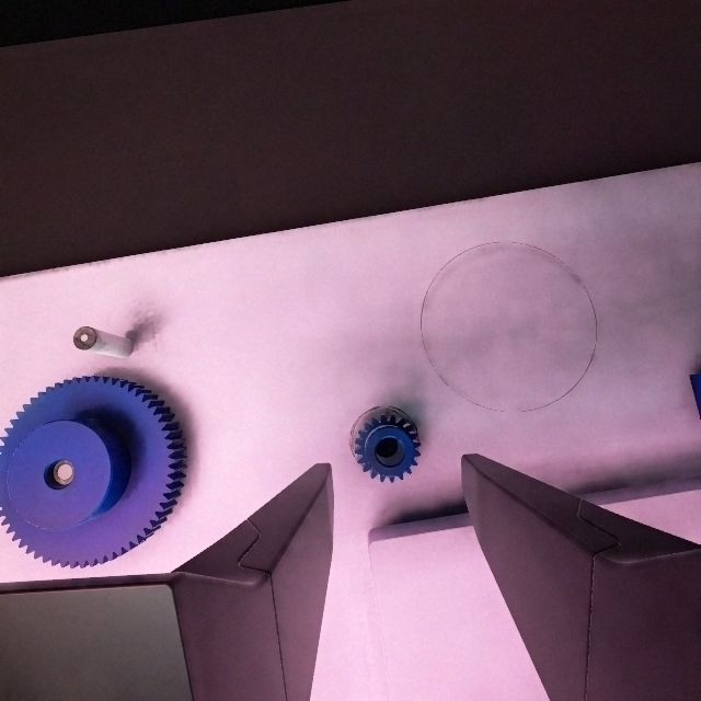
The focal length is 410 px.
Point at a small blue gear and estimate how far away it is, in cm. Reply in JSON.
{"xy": [405, 436], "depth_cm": 12.3}
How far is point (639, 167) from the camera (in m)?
0.162
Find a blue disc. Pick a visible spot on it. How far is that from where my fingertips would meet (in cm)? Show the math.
Where the fingertips would meet: pixel (396, 478), depth ≈ 10.7 cm
Blue disc: pixel (140, 460), depth ≈ 13.5 cm
Forward = object depth − fingertip depth = 13.5 − 10.7 = 2.8 cm
Right of the fingertips ≈ -8.2 cm
Down from the fingertips ≈ 0.3 cm
Total distance = √(forward² + right² + down²) = √(2.8² + (-8.2)² + 0.3²) = 8.7 cm
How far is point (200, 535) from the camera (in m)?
0.141
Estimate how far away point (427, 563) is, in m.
0.125
